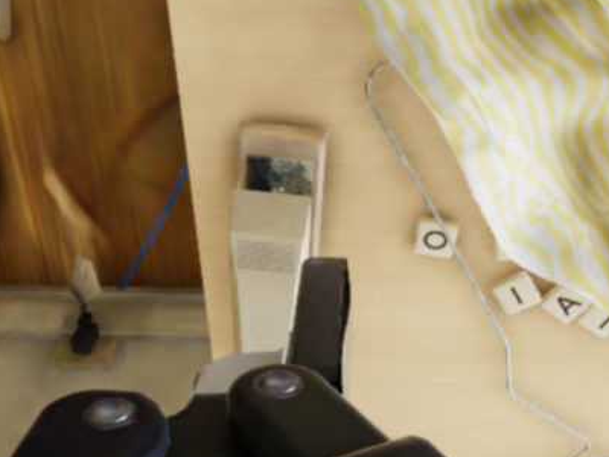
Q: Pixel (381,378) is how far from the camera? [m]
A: 0.548
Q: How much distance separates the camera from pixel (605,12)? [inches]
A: 15.2
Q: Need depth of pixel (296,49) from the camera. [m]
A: 0.453
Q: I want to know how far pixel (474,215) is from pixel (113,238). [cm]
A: 99.7
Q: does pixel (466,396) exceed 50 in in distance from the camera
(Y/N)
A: N.
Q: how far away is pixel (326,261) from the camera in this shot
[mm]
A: 158
